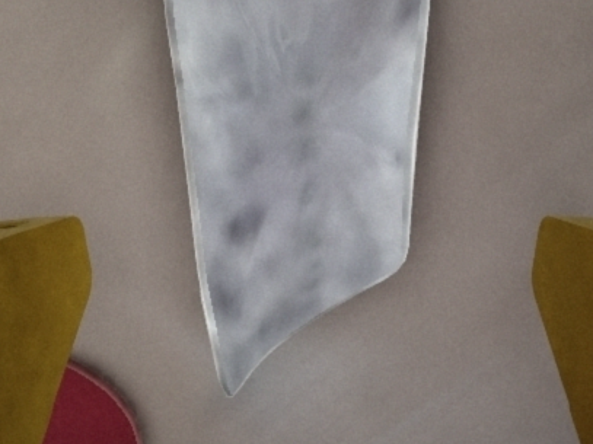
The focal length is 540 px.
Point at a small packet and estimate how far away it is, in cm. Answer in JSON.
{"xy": [257, 80], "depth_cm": 11.1}
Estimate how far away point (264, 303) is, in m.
0.126
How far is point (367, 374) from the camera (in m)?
0.179
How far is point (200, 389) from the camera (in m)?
0.180
